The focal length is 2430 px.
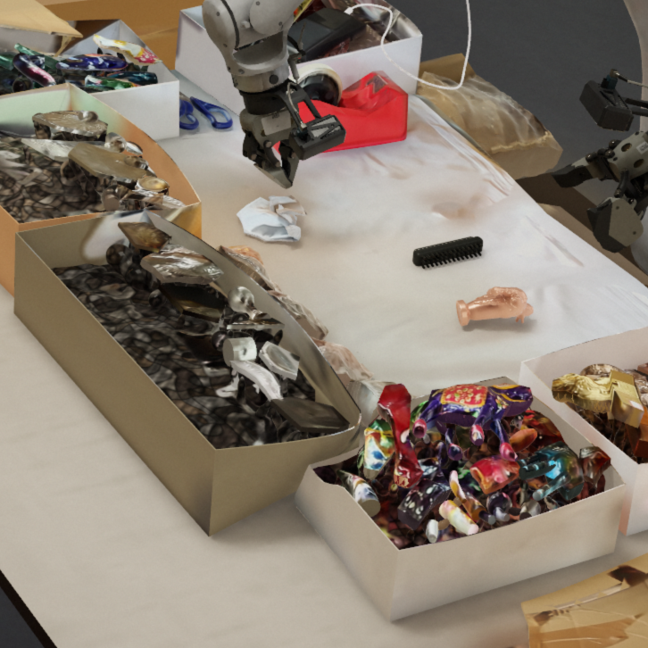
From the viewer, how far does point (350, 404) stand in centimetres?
270.4

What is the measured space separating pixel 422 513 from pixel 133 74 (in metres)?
1.08

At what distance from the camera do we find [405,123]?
3.46 m

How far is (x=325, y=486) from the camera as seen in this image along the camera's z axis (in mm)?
2620

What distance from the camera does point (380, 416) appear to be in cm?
271.6

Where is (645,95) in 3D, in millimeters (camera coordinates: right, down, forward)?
(419, -297, 3167)

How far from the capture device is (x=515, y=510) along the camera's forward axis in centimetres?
257.9

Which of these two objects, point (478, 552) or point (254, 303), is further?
point (254, 303)

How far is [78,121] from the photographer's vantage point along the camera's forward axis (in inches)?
125.96

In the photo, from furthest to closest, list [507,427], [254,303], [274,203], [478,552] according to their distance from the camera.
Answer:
[274,203] > [254,303] > [507,427] > [478,552]

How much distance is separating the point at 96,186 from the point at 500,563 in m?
0.84

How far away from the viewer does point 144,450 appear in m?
2.74

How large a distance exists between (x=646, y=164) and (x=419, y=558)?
1.618 ft

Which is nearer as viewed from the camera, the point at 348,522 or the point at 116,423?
the point at 348,522

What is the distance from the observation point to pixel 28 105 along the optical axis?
3281 mm

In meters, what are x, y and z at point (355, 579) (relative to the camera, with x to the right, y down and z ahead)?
(0.034, 0.273, 2.596)

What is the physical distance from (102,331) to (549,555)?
0.57m
